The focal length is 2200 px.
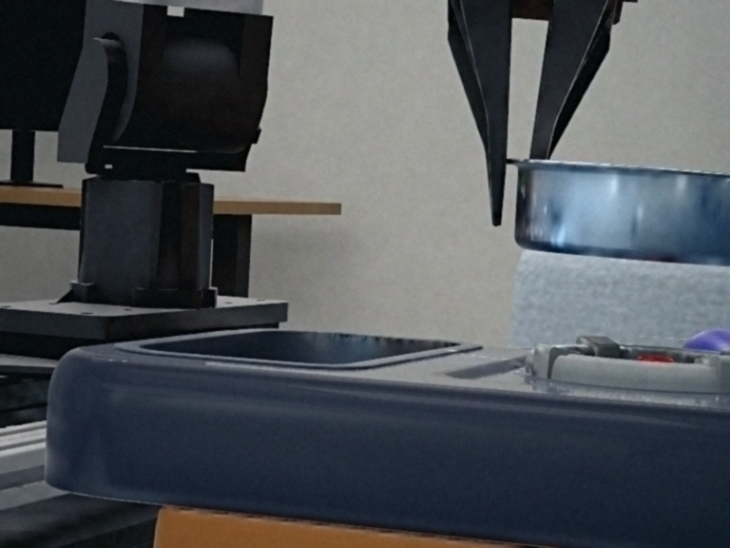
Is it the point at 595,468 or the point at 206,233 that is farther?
the point at 206,233

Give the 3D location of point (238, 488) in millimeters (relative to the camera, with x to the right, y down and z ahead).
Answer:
(-38, 64, 658)

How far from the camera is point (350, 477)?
64.5 cm

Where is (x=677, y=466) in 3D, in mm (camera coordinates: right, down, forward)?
(87, 53, 611)

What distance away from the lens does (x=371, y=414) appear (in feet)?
2.11

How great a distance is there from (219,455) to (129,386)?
36 mm

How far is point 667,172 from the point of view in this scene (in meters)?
0.71

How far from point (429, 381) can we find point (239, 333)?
0.509 feet

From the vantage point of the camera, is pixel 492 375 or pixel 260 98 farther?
pixel 260 98

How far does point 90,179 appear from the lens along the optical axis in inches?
40.46

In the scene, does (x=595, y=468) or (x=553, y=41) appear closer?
(x=595, y=468)

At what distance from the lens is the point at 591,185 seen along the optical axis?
0.72 meters

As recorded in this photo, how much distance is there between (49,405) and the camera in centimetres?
69.6

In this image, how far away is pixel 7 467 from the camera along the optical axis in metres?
0.78

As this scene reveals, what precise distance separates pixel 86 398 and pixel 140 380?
2.0cm

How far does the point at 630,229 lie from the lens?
715 mm

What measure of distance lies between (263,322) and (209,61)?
153 millimetres
